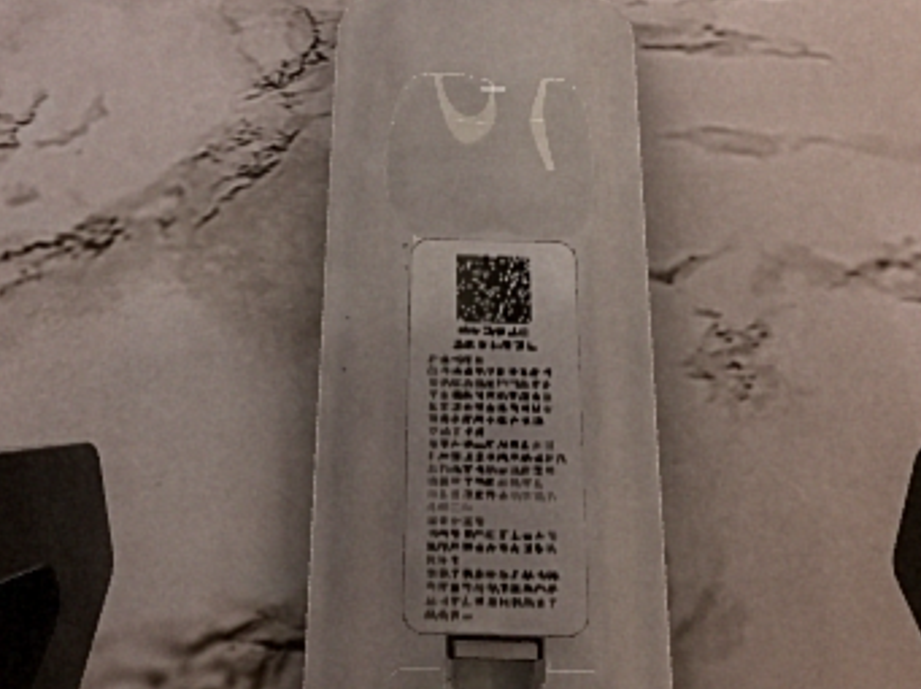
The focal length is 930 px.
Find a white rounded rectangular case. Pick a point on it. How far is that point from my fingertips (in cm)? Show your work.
Where the fingertips would meet: pixel (505, 505), depth ≈ 9.3 cm
White rounded rectangular case: pixel (433, 141), depth ≈ 14.5 cm
Forward = object depth - fingertip depth = 14.5 - 9.3 = 5.2 cm
Right of the fingertips ≈ -0.6 cm
Down from the fingertips ≈ -5.2 cm
Total distance = sqrt(forward^2 + right^2 + down^2) = sqrt(5.2^2 + (-0.6)^2 + (-5.2)^2) = 7.4 cm
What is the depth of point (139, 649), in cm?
14.2
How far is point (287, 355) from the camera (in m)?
0.156
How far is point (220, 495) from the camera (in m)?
0.149
